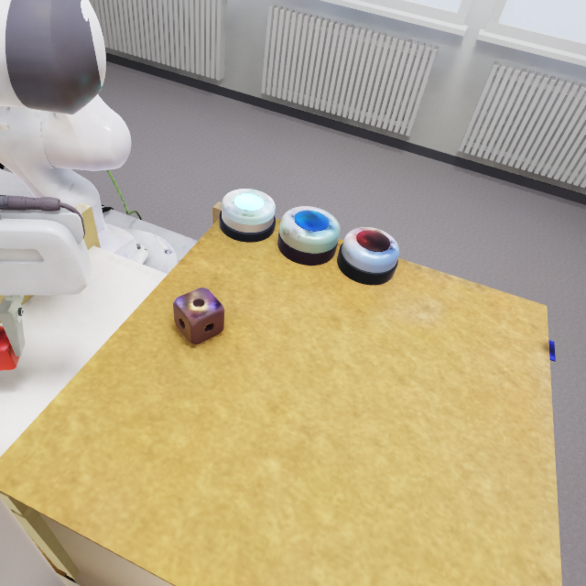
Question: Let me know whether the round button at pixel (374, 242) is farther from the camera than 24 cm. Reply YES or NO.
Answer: YES

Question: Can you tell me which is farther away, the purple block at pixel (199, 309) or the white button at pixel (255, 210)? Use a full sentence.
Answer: Of the pair the purple block at pixel (199, 309) and the white button at pixel (255, 210), the one farther out is the white button.

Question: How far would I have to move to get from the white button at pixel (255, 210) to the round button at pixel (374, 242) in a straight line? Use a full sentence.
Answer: The real-world distance between the white button at pixel (255, 210) and the round button at pixel (374, 242) is approximately 14.4 cm.

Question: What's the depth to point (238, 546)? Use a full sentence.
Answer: From the look of it, point (238, 546) is 31.2 cm from the camera.

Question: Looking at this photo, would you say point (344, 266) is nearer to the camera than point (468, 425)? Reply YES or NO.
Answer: NO

